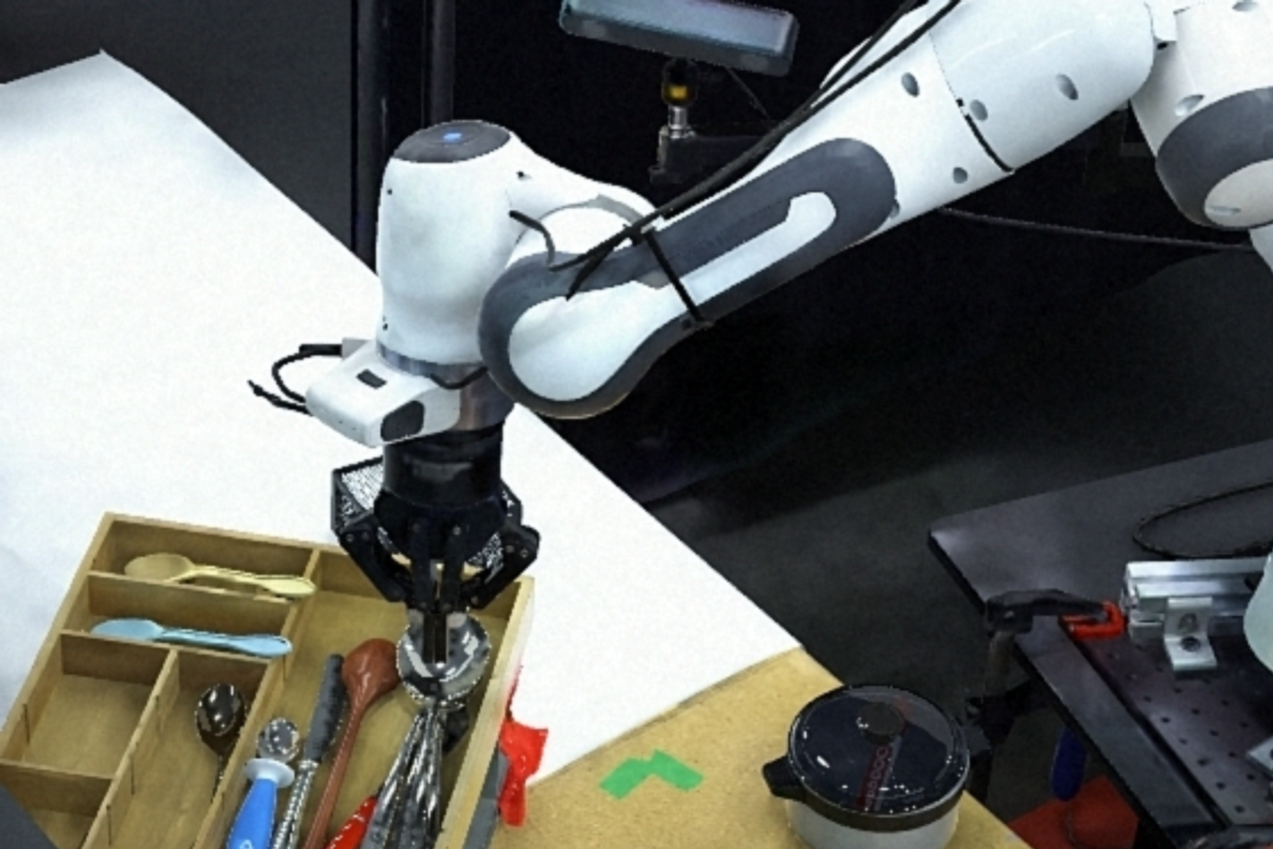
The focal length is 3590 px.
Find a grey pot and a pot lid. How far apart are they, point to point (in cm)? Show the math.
Grey pot: pixel (814, 827), depth ≈ 244.9 cm
Pot lid: pixel (852, 734), depth ≈ 244.3 cm
Difference in the image plane ≈ 6.9 cm
Depth difference = 244.9 - 244.3 = 0.6 cm
Total distance = √(difference in the image plane² + depth difference²) = √(6.9² + 0.6²) = 6.9 cm
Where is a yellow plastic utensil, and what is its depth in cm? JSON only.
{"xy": [161, 562], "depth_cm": 246.2}
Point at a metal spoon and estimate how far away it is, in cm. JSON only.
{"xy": [445, 684], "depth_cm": 237.5}
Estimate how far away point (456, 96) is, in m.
3.456
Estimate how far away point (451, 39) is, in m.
3.200
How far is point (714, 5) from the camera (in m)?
2.622
